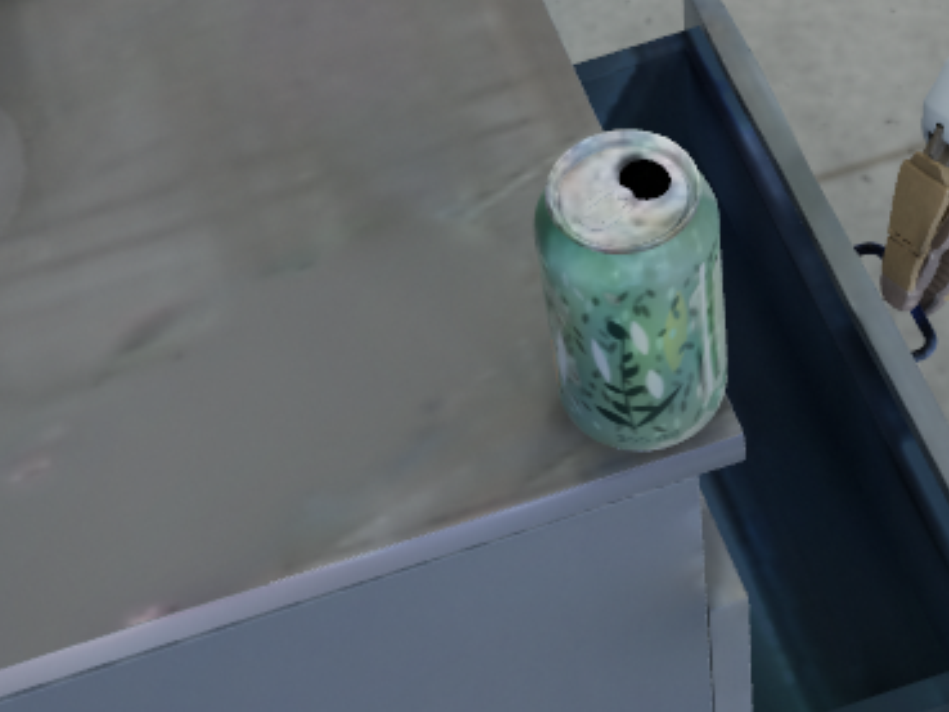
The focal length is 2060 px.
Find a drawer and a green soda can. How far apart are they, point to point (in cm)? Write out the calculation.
Drawer: at (734, 646), depth ≈ 94.2 cm
Green soda can: at (649, 366), depth ≈ 74.7 cm
Offset across the image ≈ 13.3 cm
Depth offset = 94.2 - 74.7 = 19.5 cm
Total distance = √(offset across the image² + depth offset²) = √(13.3² + 19.5²) = 23.6 cm
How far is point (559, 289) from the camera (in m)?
0.73
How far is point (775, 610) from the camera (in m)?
1.30
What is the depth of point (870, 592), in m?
1.30
